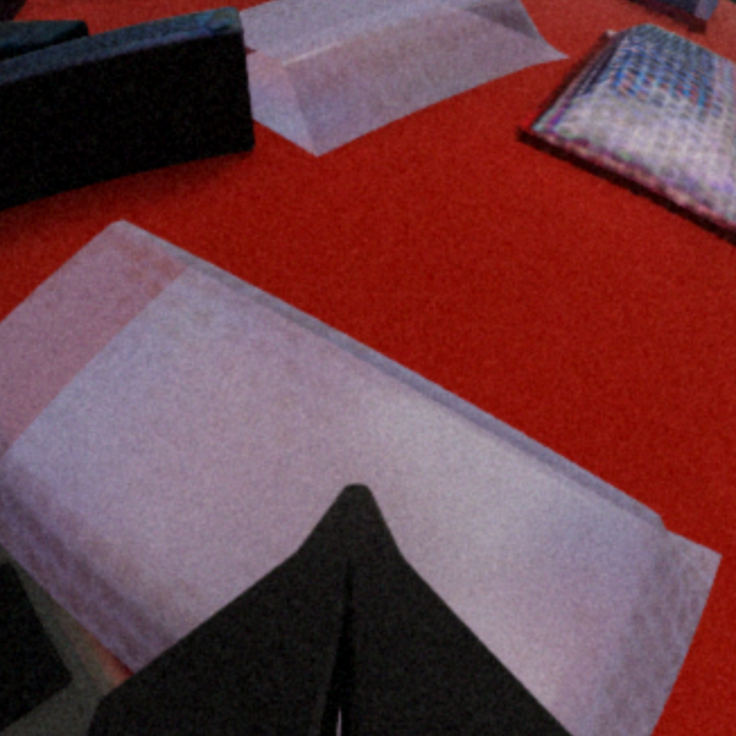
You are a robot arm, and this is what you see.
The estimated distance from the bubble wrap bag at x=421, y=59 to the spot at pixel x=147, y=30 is 15.1 cm.
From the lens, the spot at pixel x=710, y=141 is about 27.8 cm away.
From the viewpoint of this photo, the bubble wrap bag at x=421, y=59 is 30.5 cm away.
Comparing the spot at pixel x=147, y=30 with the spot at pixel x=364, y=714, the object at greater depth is the spot at pixel x=147, y=30.
